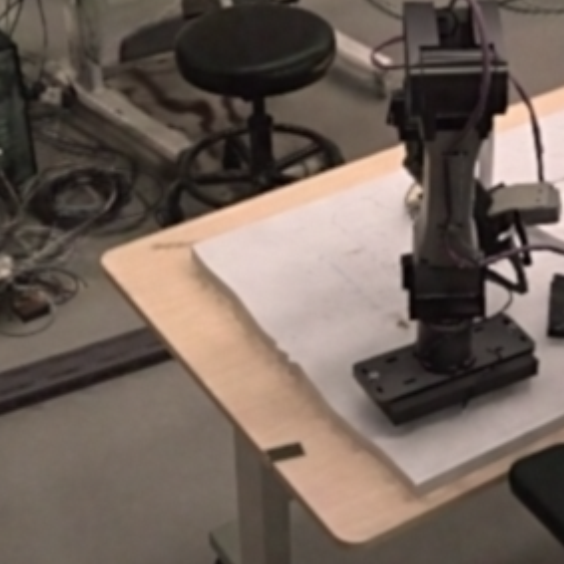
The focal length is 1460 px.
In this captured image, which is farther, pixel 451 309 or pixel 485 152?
pixel 485 152

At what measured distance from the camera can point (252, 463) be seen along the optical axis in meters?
1.989

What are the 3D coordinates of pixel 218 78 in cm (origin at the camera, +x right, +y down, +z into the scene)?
(-11.7, -37.2, 266.6)

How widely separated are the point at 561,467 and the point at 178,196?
1.648 meters

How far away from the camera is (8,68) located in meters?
2.992

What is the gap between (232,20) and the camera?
9.217 feet

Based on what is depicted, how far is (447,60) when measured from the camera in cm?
133.0

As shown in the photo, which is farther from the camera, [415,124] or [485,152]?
[485,152]

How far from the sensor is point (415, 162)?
1615 mm

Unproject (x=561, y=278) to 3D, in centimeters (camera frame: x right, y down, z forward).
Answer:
(33.5, -0.5, 175.0)

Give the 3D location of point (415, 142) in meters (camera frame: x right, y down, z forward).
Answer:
(0.150, -0.156, 1.632)

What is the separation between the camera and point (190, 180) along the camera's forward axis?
2915mm

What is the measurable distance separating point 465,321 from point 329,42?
1282 millimetres

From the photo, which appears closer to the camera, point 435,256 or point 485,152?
point 435,256

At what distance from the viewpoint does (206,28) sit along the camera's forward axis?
278.7 centimetres

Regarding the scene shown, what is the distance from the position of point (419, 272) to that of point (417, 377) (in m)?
0.128

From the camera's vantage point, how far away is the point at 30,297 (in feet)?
9.205

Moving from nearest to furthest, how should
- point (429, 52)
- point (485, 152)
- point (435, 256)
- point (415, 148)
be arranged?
point (429, 52) < point (435, 256) < point (415, 148) < point (485, 152)

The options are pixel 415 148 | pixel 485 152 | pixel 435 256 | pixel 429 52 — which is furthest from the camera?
pixel 485 152

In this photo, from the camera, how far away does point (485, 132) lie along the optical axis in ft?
4.471

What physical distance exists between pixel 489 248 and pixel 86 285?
1383 millimetres

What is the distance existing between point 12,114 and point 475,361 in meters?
1.708

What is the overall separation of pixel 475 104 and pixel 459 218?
159mm
